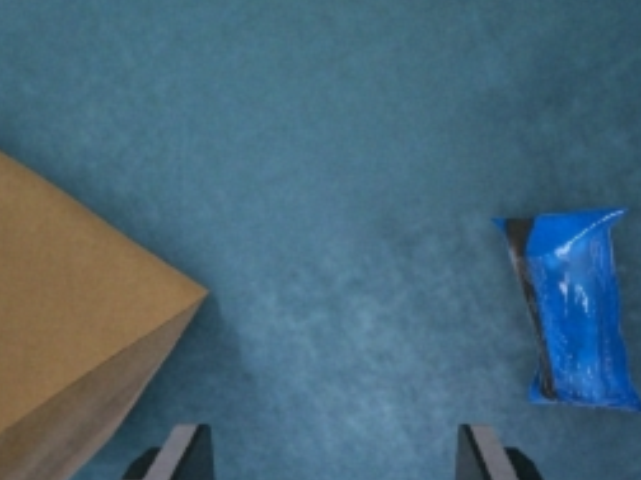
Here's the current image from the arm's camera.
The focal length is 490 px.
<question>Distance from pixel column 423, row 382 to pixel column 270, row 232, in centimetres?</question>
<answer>12.1 cm</answer>
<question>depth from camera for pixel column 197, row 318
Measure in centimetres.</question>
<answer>30.1 cm</answer>
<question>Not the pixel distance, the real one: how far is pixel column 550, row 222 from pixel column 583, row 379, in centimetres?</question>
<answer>7.2 cm</answer>
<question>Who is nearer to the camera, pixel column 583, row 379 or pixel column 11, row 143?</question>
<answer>pixel column 583, row 379</answer>
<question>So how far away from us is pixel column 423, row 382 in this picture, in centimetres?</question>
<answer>27.5 cm</answer>
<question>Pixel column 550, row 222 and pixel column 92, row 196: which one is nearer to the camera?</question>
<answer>pixel column 550, row 222</answer>
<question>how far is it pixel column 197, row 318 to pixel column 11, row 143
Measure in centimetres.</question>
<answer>15.0 cm</answer>
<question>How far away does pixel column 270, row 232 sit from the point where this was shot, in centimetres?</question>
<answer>27.5 cm</answer>
